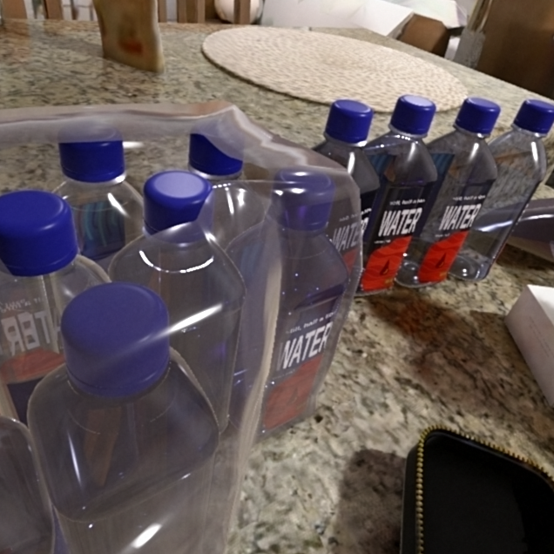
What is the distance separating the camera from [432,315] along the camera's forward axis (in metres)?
0.43

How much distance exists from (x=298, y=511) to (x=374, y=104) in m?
0.43

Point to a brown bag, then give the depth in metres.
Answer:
[130,25], 0.480 metres

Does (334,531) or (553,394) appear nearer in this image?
(334,531)

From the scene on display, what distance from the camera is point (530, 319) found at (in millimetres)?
403

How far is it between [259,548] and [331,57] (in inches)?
25.00

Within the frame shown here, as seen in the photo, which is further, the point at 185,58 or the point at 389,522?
the point at 185,58

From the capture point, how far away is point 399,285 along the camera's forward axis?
18.19 inches

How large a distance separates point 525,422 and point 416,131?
0.24 meters

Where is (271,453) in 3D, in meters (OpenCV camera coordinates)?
(-0.004, 0.116, 0.299)

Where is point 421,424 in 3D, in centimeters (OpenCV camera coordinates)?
(10.6, 10.9, 33.6)

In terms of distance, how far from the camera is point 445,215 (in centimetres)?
39.8

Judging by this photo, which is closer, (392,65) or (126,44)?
(126,44)

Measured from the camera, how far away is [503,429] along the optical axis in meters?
0.34

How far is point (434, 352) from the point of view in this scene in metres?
0.40

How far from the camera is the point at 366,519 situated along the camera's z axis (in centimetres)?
27.6

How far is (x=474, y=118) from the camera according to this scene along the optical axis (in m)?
0.36

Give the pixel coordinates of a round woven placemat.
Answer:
(287, 64)

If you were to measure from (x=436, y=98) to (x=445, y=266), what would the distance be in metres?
0.25
